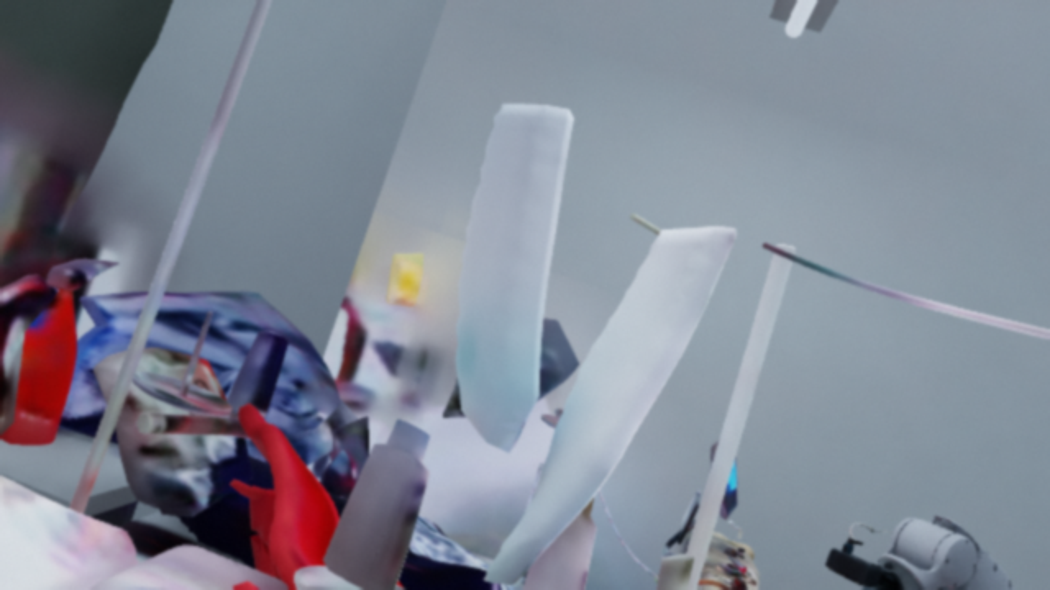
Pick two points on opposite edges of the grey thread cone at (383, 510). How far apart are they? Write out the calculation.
Real span ≈ 11.0 cm
Endpoints: (354, 584), (417, 427)
Span in pixels = √((417 - 354)² + (584 - 427)²) = 169 px
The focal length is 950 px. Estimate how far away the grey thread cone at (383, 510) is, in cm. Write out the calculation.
Depth = focal length · real span / span in pixels = 950 · 11.0 / 169 = 61.8 cm
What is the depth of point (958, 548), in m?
1.36
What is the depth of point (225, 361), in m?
1.82
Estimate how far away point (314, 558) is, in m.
0.88
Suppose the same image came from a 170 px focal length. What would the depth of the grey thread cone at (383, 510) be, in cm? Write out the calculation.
Depth = focal length · real span / span in pixels = 170 · 11.0 / 169 = 11.1 cm
